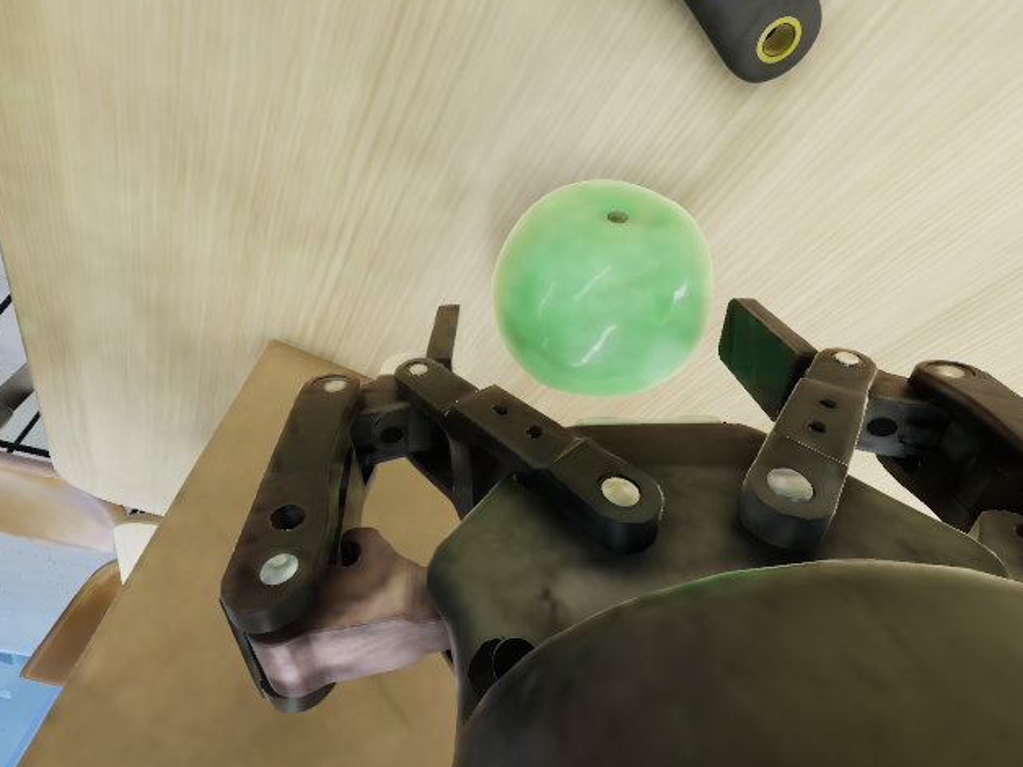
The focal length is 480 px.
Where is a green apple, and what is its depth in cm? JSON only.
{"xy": [595, 285], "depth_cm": 13.9}
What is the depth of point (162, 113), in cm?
18.2
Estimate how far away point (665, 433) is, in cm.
9.3
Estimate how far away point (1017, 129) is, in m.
0.16
